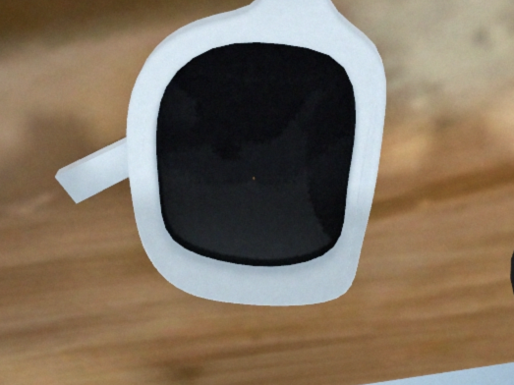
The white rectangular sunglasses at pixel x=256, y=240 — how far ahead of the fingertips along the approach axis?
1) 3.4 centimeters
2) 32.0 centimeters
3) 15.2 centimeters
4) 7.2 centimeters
1)
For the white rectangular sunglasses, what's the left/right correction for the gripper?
right by 0.6 centimeters
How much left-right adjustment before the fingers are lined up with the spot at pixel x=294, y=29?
right by 1.1 centimeters
